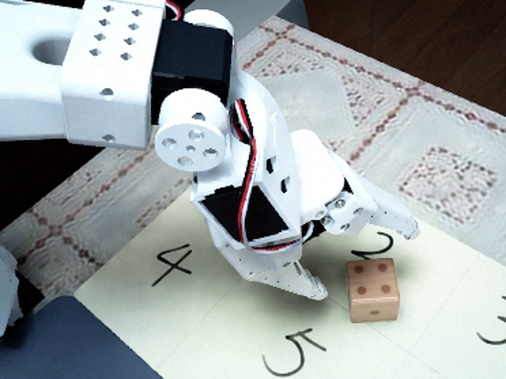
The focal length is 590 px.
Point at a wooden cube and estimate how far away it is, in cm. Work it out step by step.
Position in the image: (373, 296)
Edge pixels: (370, 259), (375, 321)
Size in the image = √((375 - 370)² + (321 - 259)²) = 62 px
Physical size ≈ 3.8 cm
Distance from the camera = focal length · physical size / size in the image = 590 · 3.8 / 62 = 36.2 cm
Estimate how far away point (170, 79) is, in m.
0.199
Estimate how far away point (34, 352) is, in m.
0.375
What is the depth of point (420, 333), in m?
0.357
